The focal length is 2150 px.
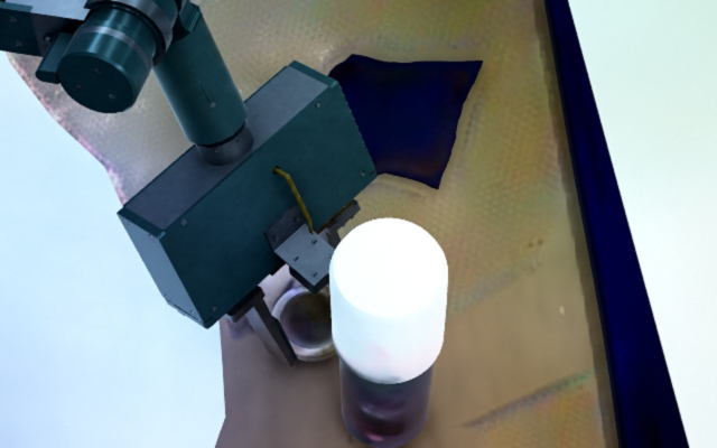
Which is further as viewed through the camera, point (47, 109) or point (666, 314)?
point (47, 109)

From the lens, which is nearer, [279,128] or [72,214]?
[279,128]

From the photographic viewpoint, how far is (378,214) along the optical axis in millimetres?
1452

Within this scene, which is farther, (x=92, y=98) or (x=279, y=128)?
(x=279, y=128)

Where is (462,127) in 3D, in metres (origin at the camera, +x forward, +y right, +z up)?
(1.483, 0.072, 0.067)

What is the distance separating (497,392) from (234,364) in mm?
172

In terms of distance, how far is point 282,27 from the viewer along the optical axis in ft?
4.998

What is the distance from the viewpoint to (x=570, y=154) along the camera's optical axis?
1461mm

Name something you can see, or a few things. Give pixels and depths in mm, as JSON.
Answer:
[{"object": "dark navy rectangular slab", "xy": [642, 360], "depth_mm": 1366}]

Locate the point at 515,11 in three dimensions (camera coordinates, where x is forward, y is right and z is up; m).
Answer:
(1.527, 0.112, 0.151)

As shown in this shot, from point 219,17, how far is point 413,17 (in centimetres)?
13.9

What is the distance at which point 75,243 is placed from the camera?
4.734 feet

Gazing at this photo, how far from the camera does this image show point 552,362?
1399 millimetres

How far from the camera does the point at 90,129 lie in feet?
4.875

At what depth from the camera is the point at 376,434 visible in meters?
1.347

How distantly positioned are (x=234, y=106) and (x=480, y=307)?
0.251 meters

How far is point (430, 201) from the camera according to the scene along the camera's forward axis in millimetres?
1456

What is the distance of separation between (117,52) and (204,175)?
0.154 meters
